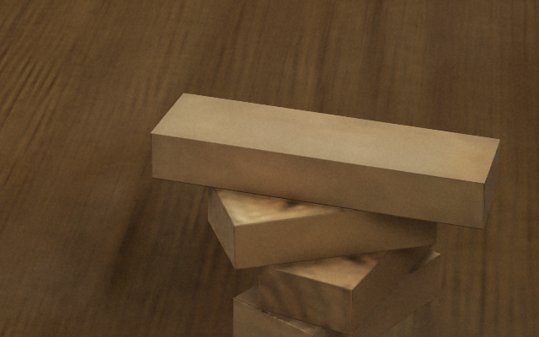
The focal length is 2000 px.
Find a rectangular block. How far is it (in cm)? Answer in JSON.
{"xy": [343, 176], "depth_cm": 55.1}
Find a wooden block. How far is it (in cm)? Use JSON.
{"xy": [330, 297], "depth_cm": 54.9}
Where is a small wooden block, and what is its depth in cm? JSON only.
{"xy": [245, 237], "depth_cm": 54.8}
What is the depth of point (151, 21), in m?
0.860
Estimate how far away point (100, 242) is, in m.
0.688
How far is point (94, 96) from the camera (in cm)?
79.2
